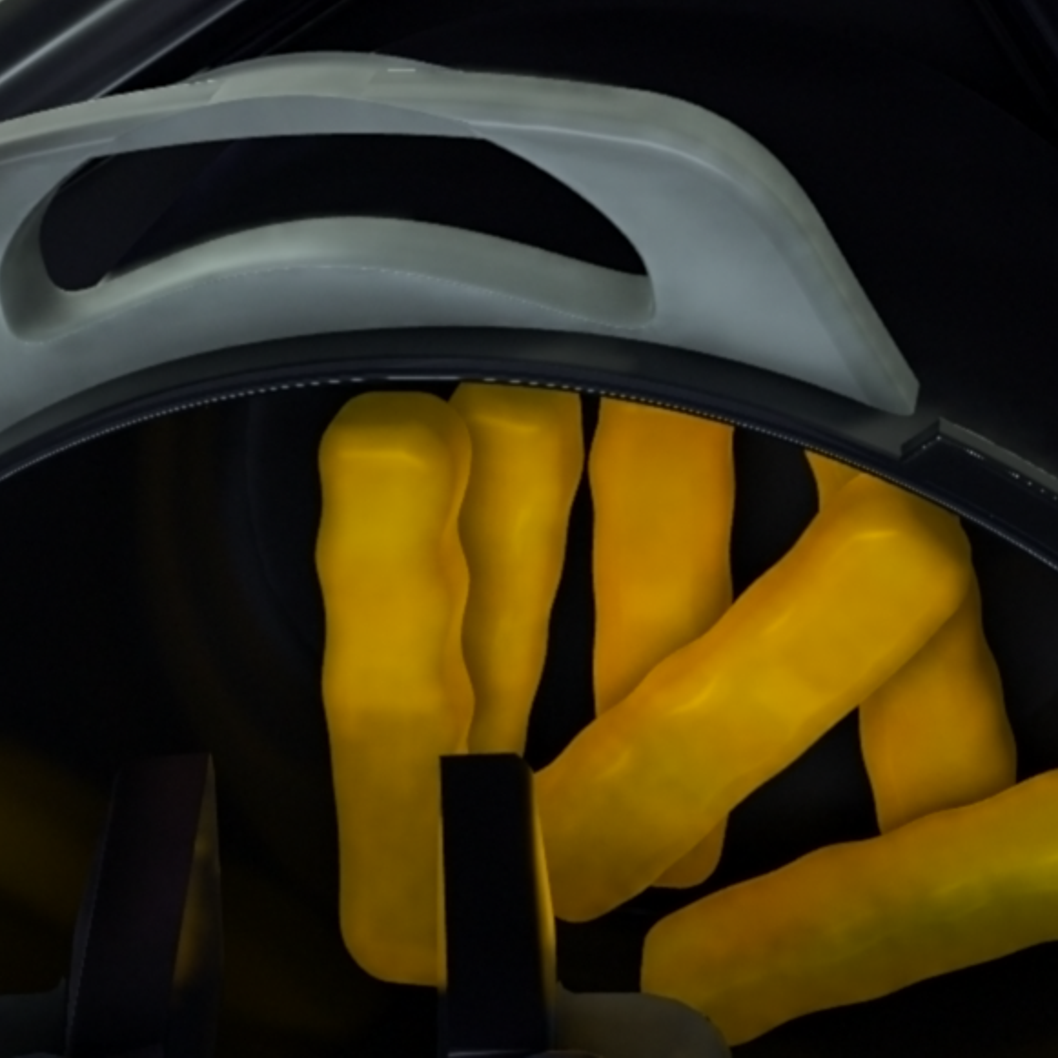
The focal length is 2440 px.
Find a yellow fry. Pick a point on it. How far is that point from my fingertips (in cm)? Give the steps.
Where the fingertips would meet: pixel (335, 854), depth ≈ 19.0 cm
Yellow fry: pixel (386, 867), depth ≈ 21.4 cm
Ahead = object depth − fingertip depth = 21.4 − 19.0 = 2.4 cm
Right of the fingertips ≈ 0.3 cm
Down from the fingertips ≈ 0.6 cm
Total distance = √(ahead² + right² + down²) = √(2.4² + 0.3² + 0.6²) = 2.5 cm
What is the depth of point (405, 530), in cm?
20.4
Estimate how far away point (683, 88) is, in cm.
17.2
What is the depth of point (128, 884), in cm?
16.9
